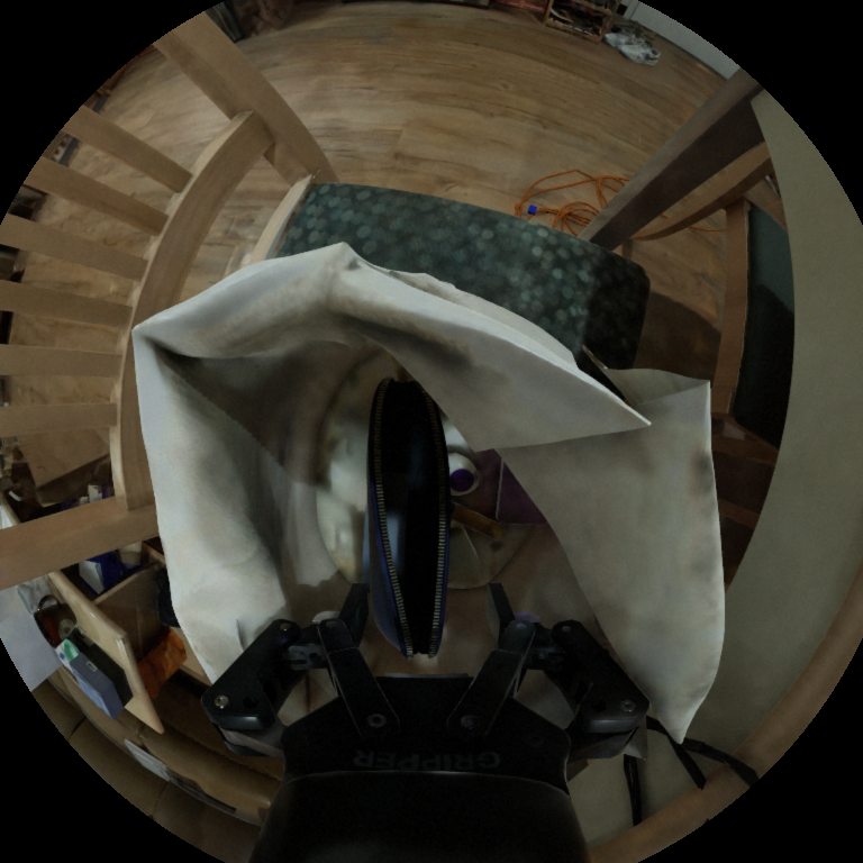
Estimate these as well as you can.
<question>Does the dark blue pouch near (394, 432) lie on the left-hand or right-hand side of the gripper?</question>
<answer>I'd say left.</answer>
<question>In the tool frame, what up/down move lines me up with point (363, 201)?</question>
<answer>You'd move 0.319 metres up.</answer>
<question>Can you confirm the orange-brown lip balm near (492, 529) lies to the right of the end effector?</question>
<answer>Yes</answer>
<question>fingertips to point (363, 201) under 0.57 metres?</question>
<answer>Yes</answer>
